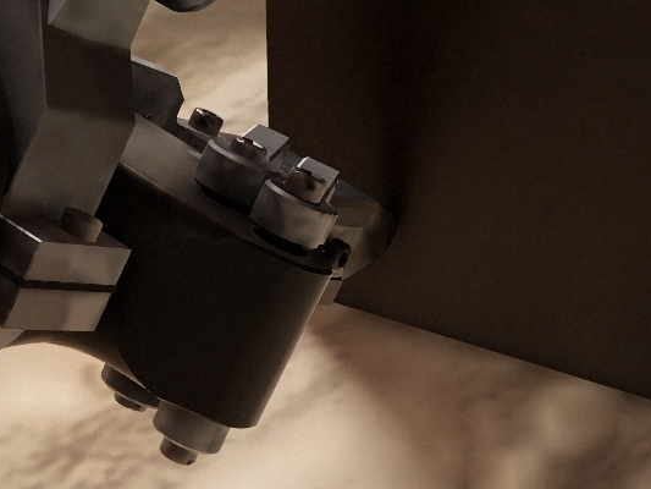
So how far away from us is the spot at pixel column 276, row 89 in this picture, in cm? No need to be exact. ~37 centimeters.
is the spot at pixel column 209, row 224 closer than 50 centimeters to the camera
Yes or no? Yes.
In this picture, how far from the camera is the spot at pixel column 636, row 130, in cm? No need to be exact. ~34 centimeters.
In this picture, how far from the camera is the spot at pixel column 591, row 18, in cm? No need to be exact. ~33 centimeters.
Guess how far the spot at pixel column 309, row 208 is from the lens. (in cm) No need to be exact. ~26 centimeters.
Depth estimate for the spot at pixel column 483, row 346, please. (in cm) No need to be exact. ~40 centimeters.
